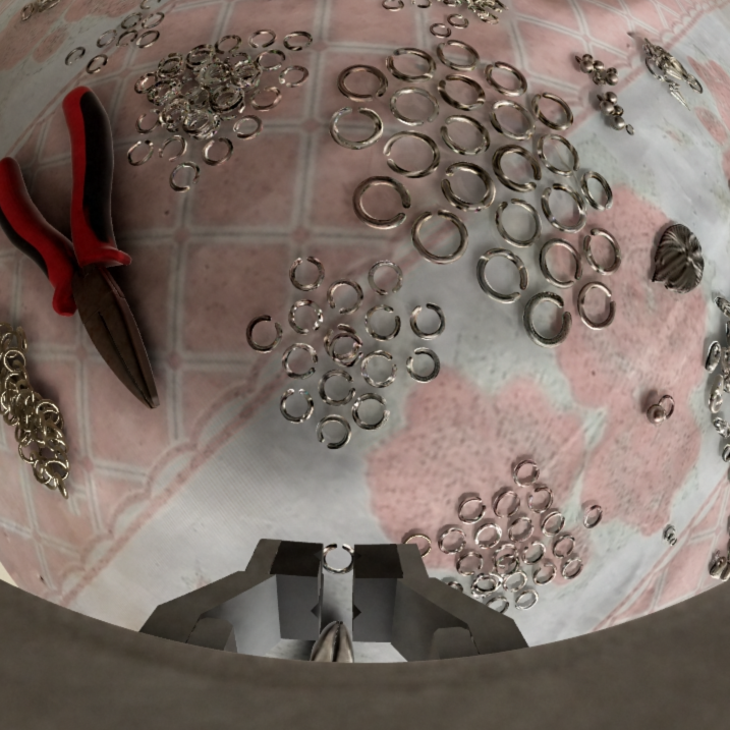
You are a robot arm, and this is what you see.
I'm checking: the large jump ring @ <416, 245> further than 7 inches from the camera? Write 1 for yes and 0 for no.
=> 0
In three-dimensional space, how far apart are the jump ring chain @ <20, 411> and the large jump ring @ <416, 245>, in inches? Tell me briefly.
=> 5.5 inches
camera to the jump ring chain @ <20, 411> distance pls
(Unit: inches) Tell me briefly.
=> About 3.7 inches.
